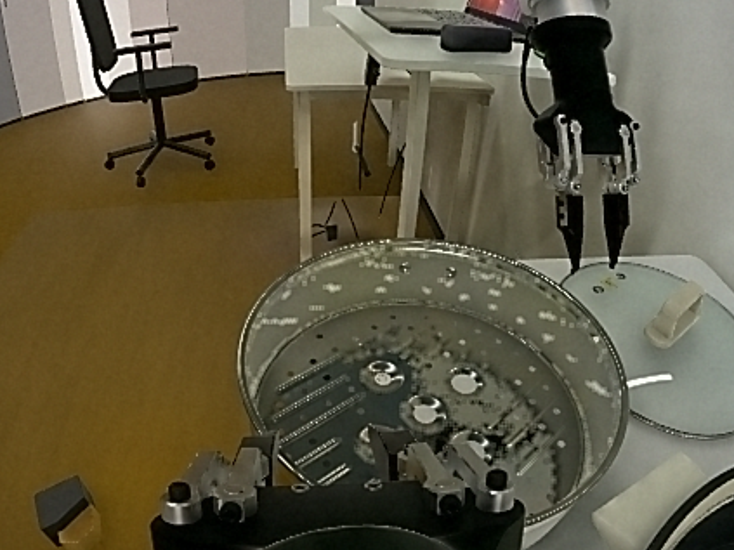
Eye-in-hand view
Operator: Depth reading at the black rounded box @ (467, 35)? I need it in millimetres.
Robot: 627 mm
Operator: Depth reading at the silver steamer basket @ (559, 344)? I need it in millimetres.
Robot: 442 mm
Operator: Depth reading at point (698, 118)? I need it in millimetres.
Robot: 624 mm
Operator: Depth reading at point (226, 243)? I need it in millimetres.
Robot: 1932 mm
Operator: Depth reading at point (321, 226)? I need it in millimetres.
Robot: 2060 mm
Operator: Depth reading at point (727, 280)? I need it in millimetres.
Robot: 595 mm
